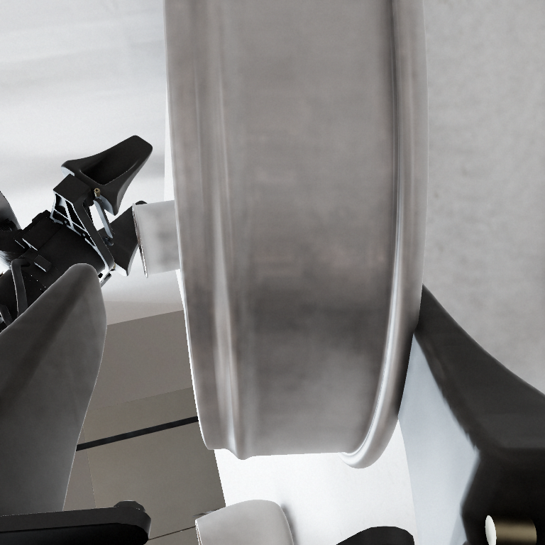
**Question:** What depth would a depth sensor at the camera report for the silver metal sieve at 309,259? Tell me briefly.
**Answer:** Approximately 0.121 meters.

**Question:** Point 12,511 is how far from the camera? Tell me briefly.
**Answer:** It's roughly 0.103 meters from the lens.

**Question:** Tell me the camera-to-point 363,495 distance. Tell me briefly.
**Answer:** 0.325 meters.

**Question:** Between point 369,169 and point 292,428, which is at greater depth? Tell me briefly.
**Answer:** Point 292,428 is farther.

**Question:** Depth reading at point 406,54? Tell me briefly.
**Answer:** 0.110 meters from the camera.

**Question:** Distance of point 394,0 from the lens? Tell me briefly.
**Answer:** Around 0.112 meters.

